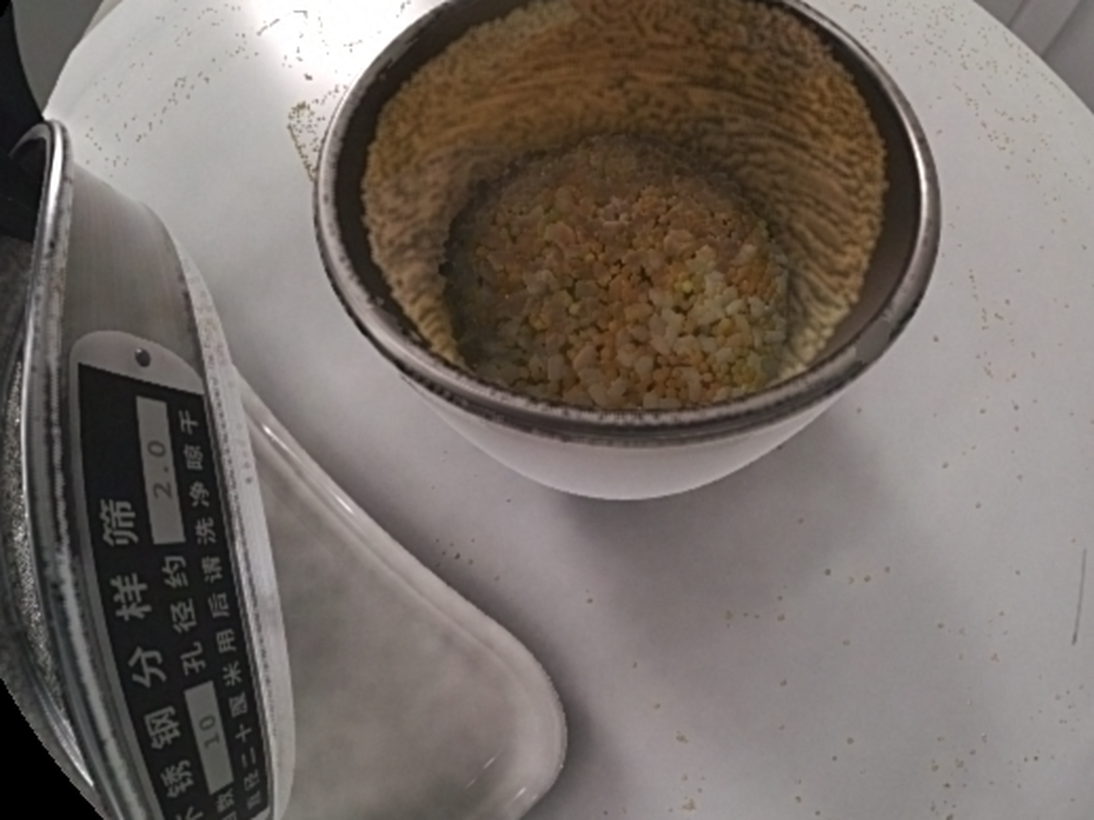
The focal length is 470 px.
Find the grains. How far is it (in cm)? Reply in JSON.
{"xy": [627, 291], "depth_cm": 7.6}
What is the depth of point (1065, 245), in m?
0.124
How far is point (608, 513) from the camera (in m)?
0.102
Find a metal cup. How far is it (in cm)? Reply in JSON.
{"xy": [850, 230], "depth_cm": 5.8}
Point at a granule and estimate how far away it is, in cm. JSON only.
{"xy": [509, 336], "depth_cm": 7.4}
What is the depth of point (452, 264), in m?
0.076
